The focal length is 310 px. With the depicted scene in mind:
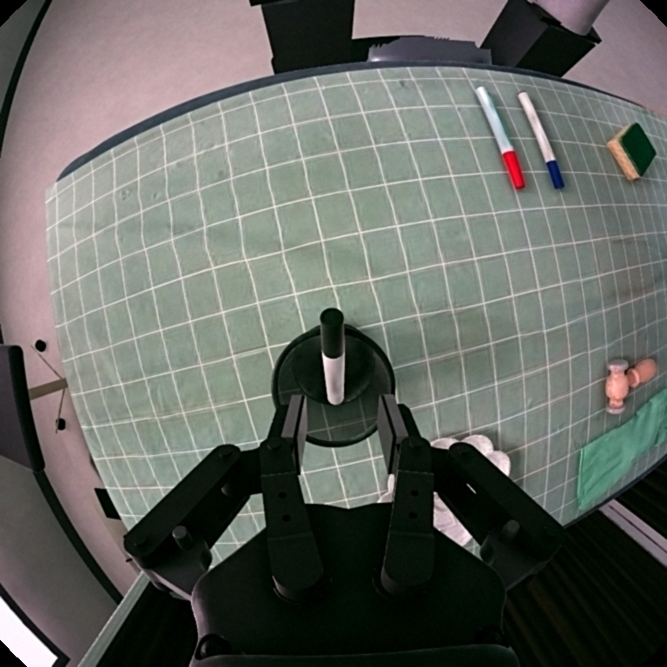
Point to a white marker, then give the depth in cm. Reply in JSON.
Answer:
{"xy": [333, 383], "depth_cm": 25.3}

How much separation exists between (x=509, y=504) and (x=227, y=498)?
104 millimetres

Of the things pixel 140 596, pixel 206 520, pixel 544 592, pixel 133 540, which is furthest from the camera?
pixel 544 592

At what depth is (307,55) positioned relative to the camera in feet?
1.317

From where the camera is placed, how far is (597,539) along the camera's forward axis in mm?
423

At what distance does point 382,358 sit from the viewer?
8.47 inches

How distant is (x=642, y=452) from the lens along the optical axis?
1.042ft

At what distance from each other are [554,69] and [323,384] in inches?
31.80

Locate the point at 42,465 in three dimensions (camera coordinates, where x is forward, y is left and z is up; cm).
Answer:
(62.9, 94.2, -42.6)

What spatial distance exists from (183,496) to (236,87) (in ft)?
1.343

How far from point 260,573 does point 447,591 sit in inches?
1.88

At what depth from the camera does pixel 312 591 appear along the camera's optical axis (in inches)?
2.16

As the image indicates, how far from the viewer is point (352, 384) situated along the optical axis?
0.312 m

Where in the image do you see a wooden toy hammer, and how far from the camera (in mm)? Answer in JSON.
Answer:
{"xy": [640, 373], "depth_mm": 291}

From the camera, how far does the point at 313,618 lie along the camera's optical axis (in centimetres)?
5.1

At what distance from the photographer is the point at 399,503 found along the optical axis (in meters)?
0.080

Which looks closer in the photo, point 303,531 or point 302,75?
point 303,531

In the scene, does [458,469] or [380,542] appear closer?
[380,542]

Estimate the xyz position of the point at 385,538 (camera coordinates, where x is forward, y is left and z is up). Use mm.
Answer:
(74, -15, -58)
